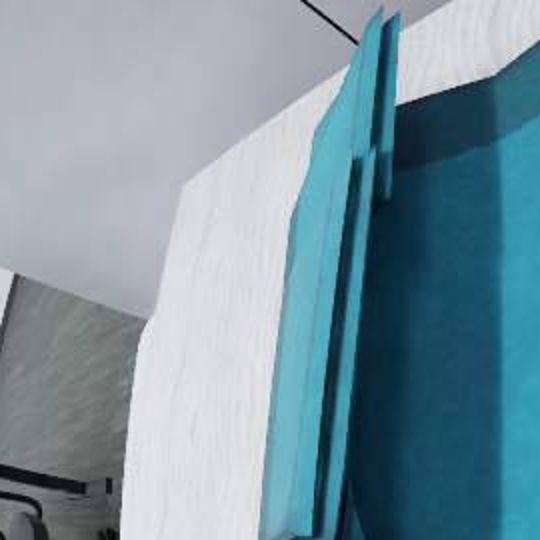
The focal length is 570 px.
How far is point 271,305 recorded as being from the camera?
0.663 feet

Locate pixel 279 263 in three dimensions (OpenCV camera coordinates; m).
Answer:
(0.003, -0.003, 0.208)

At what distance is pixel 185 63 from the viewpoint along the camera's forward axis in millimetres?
298

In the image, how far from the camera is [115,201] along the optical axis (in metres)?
0.41

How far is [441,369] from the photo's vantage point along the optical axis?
4.95 inches

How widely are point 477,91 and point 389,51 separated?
3.5cm

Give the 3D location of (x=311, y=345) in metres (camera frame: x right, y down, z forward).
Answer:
(0.007, 0.014, 0.105)

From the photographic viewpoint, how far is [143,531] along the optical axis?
0.23m

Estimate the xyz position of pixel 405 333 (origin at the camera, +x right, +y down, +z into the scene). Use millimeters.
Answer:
(33, 16, 139)

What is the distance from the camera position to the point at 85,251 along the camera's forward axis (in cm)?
48.0

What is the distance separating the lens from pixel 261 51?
287 mm

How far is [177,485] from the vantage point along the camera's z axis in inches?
8.50

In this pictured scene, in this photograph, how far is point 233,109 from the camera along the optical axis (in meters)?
0.33
